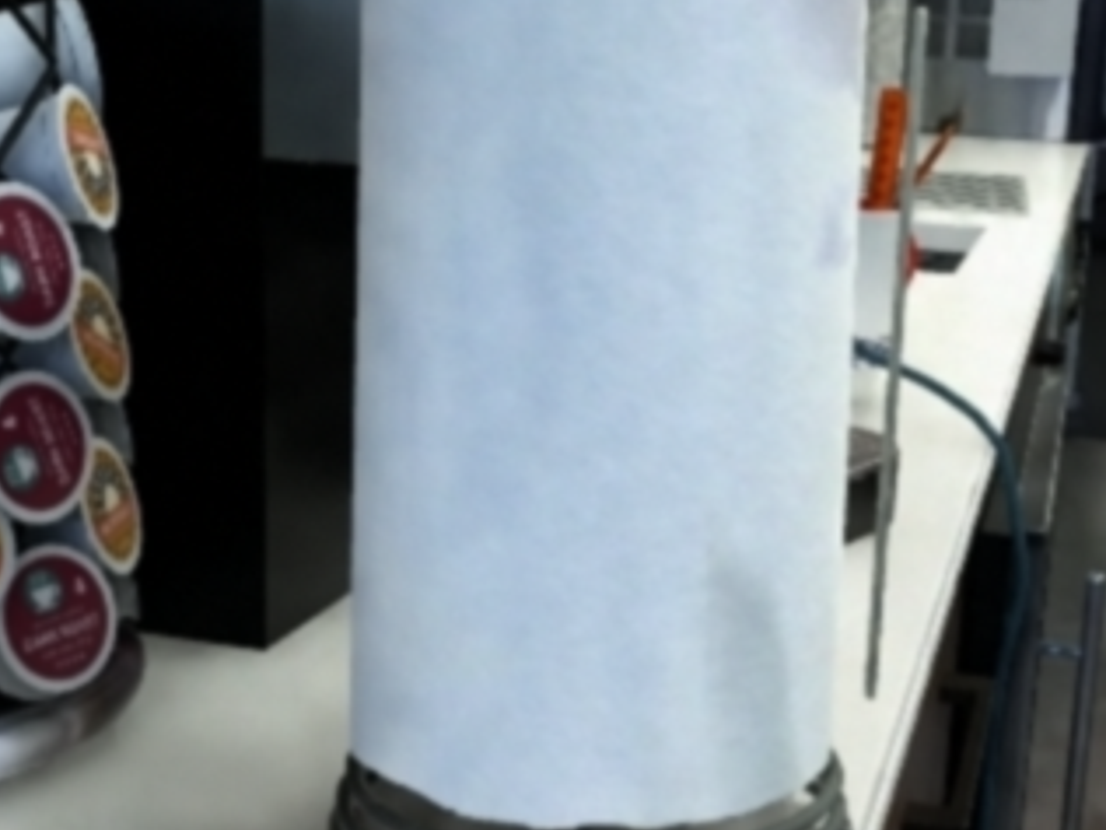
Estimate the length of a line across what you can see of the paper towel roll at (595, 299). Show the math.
Real size ≈ 14.1 cm
Edges: (357, 294), (853, 305)
Apparent size = √((853 - 357)² + (305 - 294)²) = 496 px
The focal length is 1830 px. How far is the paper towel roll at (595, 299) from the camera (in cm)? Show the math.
Depth = focal length × real size / apparent size = 1830 × 14.1 / 496 = 52.0 cm
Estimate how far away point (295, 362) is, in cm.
75.1
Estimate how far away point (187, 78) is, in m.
0.71
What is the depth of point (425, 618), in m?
0.51
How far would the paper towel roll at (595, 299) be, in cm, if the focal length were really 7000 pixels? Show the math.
Depth = focal length × real size / apparent size = 7000 × 14.1 / 496 = 199.0 cm
